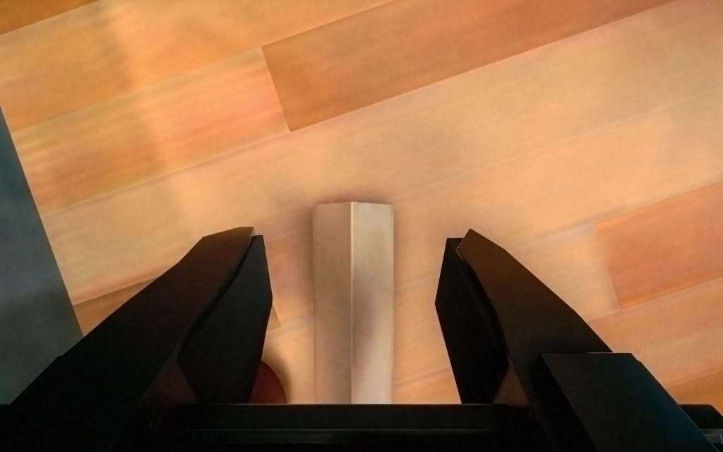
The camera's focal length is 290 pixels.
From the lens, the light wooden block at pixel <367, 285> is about 8.2 centimeters away.
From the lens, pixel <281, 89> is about 9.5 centimeters away.
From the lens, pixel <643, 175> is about 9.6 centimeters away.
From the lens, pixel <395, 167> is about 9.6 centimeters away.
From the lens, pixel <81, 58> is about 9.5 centimeters away.
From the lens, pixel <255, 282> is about 6.5 centimeters away.
